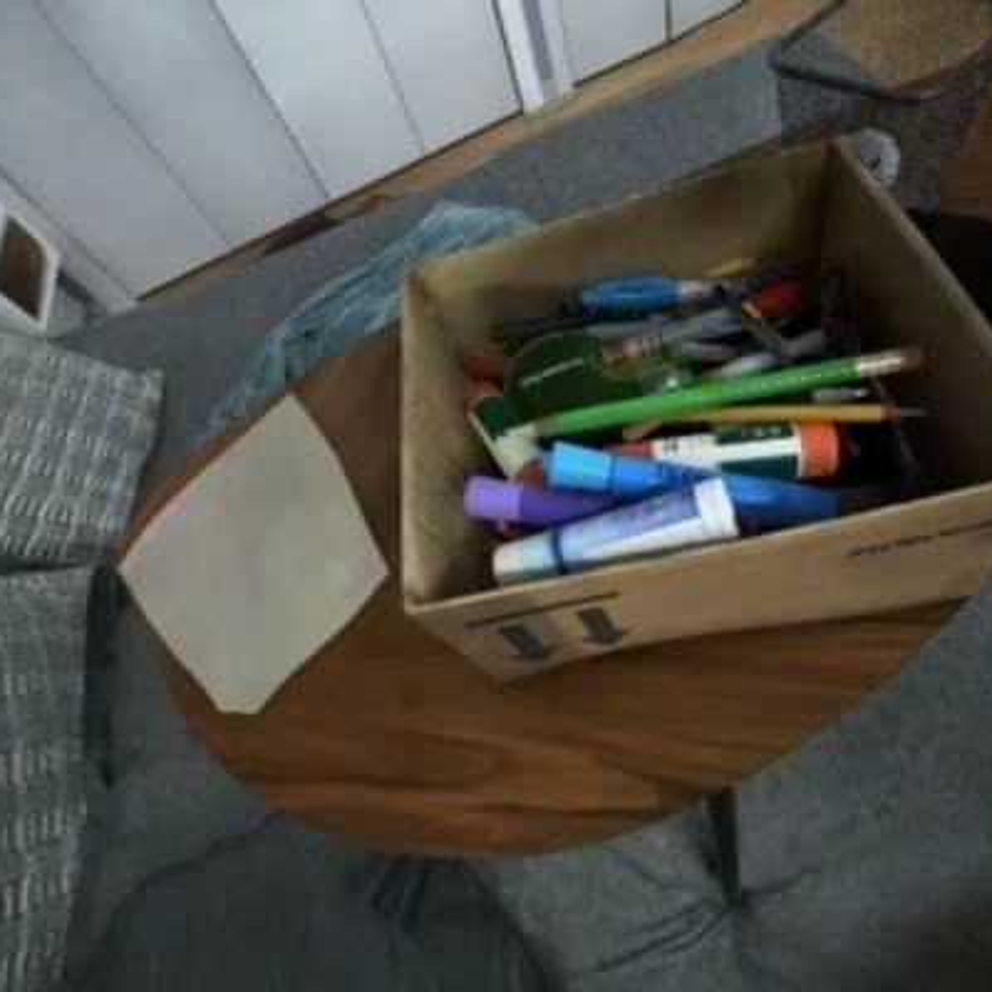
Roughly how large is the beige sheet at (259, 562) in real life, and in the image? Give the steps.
Real span ≈ 14.4 cm
Edge pixels: (168, 645), (348, 483)
Span in pixels = √((348 − 168)² + (645 − 483)²) = 242 px
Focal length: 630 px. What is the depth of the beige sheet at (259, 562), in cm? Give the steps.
Distance from the camera = focal length × real span ÷ span in pixels = 630 × 14.4 ÷ 242 = 37.5 cm
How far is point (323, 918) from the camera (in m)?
0.67
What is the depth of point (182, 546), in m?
0.42
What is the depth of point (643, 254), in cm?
34.3
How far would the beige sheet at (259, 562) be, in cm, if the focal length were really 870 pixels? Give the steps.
Distance from the camera = focal length × real span ÷ span in pixels = 870 × 14.4 ÷ 242 = 51.8 cm
